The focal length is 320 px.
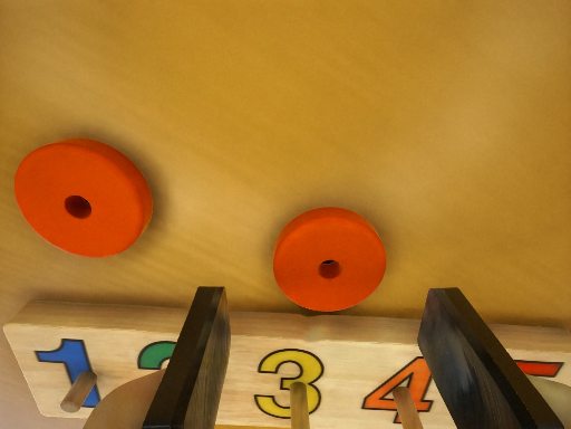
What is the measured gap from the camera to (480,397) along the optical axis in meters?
0.065

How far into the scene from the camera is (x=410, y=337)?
11.8 cm

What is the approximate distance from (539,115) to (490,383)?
0.252 feet

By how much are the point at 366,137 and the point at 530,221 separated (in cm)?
6.5

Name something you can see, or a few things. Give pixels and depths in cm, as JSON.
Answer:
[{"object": "orange ring", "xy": [364, 270], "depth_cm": 10.4}]

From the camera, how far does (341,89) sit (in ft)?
0.293

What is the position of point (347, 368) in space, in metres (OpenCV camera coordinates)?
(0.023, 0.058, 0.121)

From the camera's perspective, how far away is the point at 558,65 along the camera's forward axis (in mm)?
86

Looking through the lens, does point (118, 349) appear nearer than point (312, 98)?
No

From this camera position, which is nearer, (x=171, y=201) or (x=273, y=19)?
(x=273, y=19)

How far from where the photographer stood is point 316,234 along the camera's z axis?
9.8cm

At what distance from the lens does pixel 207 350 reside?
6.7cm

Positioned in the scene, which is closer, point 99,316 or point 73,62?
point 73,62

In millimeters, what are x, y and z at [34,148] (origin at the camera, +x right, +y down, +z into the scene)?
(-77, -20, 97)

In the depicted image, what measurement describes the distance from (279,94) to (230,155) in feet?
0.077

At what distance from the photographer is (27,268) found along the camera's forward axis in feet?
0.384

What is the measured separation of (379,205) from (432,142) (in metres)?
0.024

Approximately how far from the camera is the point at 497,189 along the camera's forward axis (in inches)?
4.03
